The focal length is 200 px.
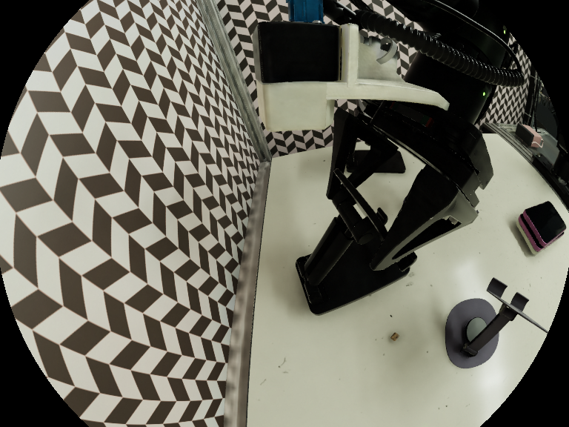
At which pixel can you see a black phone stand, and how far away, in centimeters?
(342, 281), 19.0 centimeters

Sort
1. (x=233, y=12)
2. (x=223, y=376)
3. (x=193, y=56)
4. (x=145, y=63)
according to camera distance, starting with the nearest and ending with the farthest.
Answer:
(x=145, y=63), (x=223, y=376), (x=193, y=56), (x=233, y=12)

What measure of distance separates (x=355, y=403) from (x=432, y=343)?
3.95 inches

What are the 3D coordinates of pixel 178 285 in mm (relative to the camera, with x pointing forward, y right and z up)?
(168, -104, -70)

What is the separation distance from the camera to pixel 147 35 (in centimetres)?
12.7

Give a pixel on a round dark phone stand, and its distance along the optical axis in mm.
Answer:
(462, 336), 124 mm

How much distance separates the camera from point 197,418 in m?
0.112

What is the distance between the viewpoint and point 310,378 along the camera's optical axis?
15.4 centimetres

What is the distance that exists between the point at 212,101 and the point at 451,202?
0.350 metres

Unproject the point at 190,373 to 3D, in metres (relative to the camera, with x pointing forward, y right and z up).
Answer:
(0.138, -0.094, -0.159)

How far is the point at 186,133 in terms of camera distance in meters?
0.216

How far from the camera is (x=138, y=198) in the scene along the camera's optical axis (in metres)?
0.140

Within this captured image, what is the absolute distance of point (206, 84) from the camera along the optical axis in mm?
270

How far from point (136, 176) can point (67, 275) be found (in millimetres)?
102

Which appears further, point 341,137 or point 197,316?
point 197,316

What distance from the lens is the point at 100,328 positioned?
0.251 feet

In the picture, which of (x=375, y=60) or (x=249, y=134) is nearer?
(x=375, y=60)

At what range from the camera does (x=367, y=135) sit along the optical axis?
13.9cm

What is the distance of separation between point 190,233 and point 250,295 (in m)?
0.122
